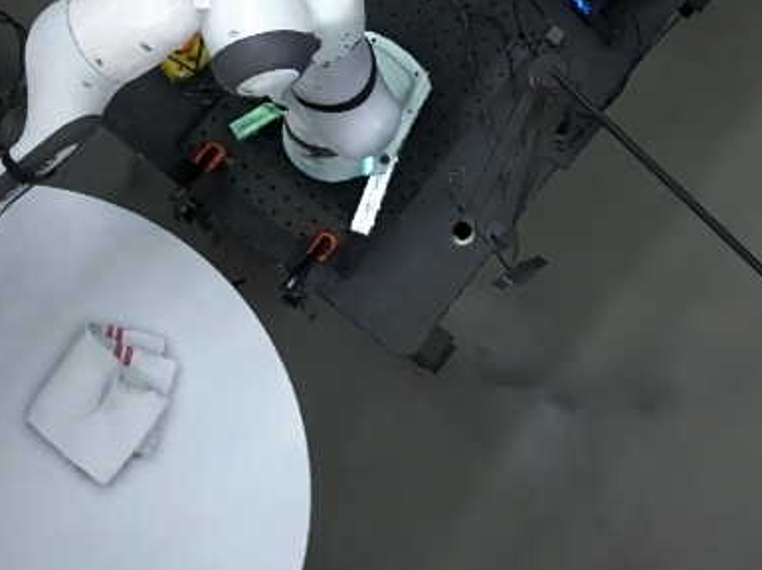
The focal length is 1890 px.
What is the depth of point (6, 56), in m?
3.501
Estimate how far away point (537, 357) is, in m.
3.469
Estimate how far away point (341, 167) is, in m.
2.615
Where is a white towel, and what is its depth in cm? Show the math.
Position in the image: (109, 394)
Endpoints: (69, 457), (157, 336)
Size in pixels = √((157 − 69)² + (457 − 336)²) = 150 px
Actual size ≈ 20.1 cm
Distance = focal length × actual size / size in pixels = 1890 × 20.1 / 150 = 253.3 cm
